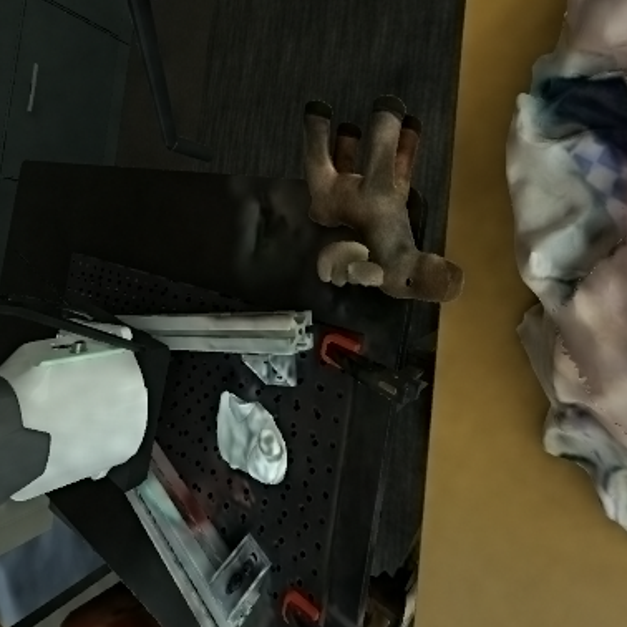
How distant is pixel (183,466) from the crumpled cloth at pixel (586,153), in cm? around 56.5 cm
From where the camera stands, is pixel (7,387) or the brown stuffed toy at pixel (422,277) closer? the brown stuffed toy at pixel (422,277)
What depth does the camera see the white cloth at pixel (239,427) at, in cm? around 46.2 cm
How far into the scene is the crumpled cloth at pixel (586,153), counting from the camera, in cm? around 17.9 cm
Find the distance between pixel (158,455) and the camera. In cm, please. around 55.7 cm
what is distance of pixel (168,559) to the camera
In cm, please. around 49.8 cm
